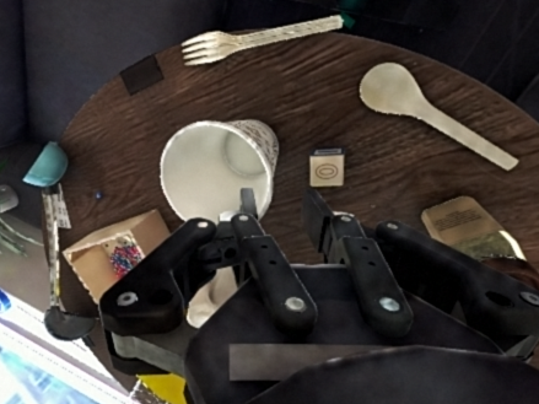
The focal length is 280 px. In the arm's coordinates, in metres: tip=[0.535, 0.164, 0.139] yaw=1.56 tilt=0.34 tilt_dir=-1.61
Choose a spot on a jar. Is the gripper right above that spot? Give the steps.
Jar: pixel (463, 225)
Where the gripper would land: (299, 150)
Offset right in the picture ≈ 0.138 m
Offset up in the picture ≈ -0.036 m
Picture right, in the arm's axes = (cos(yaw), sin(yaw)) = (cos(1.56), sin(1.56)) = (0.011, 1.000)
Picture up, in the arm's axes = (-sin(yaw), cos(yaw)) = (-1.000, 0.011)
Move = offset right · picture right + offset up · picture up = 0.138 · (0.011, 1.000) + (-0.036) · (-1.000, 0.011) = (0.038, 0.138) m
New position = tip + move = (0.535, 0.164) + (0.038, 0.138) = (0.573, 0.302) m
Distance to move = √(0.038² + 0.138²) = 0.143 m
Lined up (within 0.02 m)? 0.143 ≥ 0.02, so no
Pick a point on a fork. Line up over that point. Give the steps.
Fork: pixel (219, 42)
Where the gripper would land: (299, 150)
Offset right in the picture ≈ -0.084 m
Offset up in the picture ≈ 0.097 m
Picture right, in the arm's axes = (cos(yaw), sin(yaw)) = (cos(1.56), sin(1.56)) = (0.011, 1.000)
Picture up, in the arm's axes = (-sin(yaw), cos(yaw)) = (-1.000, 0.011)
Move = offset right · picture right + offset up · picture up = -0.084 · (0.011, 1.000) + 0.097 · (-1.000, 0.011) = (-0.098, -0.083) m
New position = tip + move = (0.535, 0.164) + (-0.098, -0.083) = (0.437, 0.081) m
Distance to move = √((-0.098)² + (-0.083)²) = 0.128 m
Lined up already (within 0.02 m)? 0.128 ≥ 0.02, so no
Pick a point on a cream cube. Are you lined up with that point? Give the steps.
Cream cube: pixel (329, 167)
Where the gripper would land: (299, 150)
Offset right in the picture ≈ 0.031 m
Offset up in the picture ≈ -0.006 m
Picture right, in the arm's axes = (cos(yaw), sin(yaw)) = (cos(1.56), sin(1.56)) = (0.011, 1.000)
Picture up, in the arm's axes = (-sin(yaw), cos(yaw)) = (-1.000, 0.011)
Move = offset right · picture right + offset up · picture up = 0.031 · (0.011, 1.000) + (-0.006) · (-1.000, 0.011) = (0.006, 0.031) m
New position = tip + move = (0.535, 0.164) + (0.006, 0.031) = (0.541, 0.195) m
Distance to move = √(0.006² + 0.031²) = 0.032 m
Lined up (within 0.02 m)? 0.032 ≥ 0.02, so no
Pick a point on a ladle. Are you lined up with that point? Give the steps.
Ladle: pixel (53, 205)
Where the gripper would land: (299, 150)
Offset right in the picture ≈ -0.353 m
Offset up in the picture ≈ -0.115 m
Picture right, in the arm's axes = (cos(yaw), sin(yaw)) = (cos(1.56), sin(1.56)) = (0.011, 1.000)
Picture up, in the arm's axes = (-sin(yaw), cos(yaw)) = (-1.000, 0.011)
Move = offset right · picture right + offset up · picture up = -0.353 · (0.011, 1.000) + (-0.115) · (-1.000, 0.011) = (0.111, -0.354) m
New position = tip + move = (0.535, 0.164) + (0.111, -0.354) = (0.646, -0.190) m
Distance to move = √(0.111² + (-0.354)²) = 0.371 m
Lined up (within 0.02 m)? 0.371 ≥ 0.02, so no
